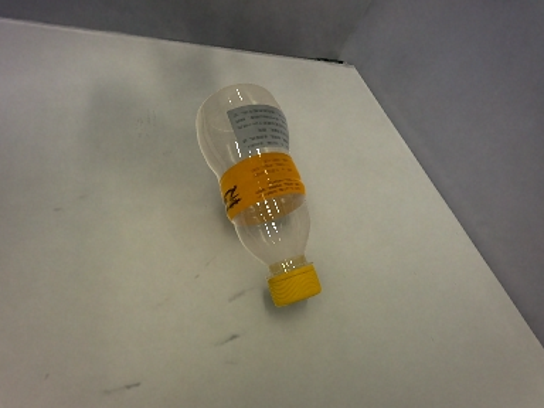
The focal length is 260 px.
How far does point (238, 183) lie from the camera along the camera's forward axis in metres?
0.160

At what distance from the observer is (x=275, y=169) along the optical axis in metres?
0.161

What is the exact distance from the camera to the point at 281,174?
16.1cm

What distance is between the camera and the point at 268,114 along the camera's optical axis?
172 mm

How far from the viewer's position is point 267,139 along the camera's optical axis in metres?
0.168

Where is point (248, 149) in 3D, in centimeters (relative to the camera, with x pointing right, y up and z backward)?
(-1.5, 3.4, -16.4)

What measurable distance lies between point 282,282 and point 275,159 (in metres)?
0.075

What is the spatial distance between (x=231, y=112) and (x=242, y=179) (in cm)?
4.5

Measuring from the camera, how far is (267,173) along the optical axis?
158 mm

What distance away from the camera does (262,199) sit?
0.155 meters

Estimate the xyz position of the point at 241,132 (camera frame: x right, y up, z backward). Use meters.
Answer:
(-0.019, 0.045, -0.164)

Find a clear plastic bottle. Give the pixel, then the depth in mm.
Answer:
(252, 114), 167 mm

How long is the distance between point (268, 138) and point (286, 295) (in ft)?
0.320

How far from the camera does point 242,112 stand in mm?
166
